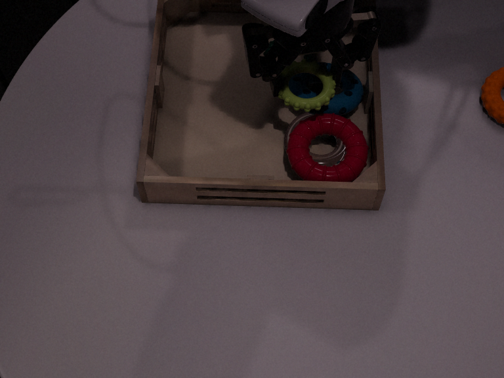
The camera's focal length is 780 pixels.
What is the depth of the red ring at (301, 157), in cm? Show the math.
True size ≈ 9.3 cm
Opposite edges: (287, 145), (368, 148)
Size in pixels = √((368 − 287)² + (148 − 145)²) = 81 px
Depth = focal length × true size / size in pixels = 780 × 9.3 / 81 = 89.6 cm
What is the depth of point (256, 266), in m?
0.875
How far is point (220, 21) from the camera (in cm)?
103.7
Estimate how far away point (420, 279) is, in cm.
86.9
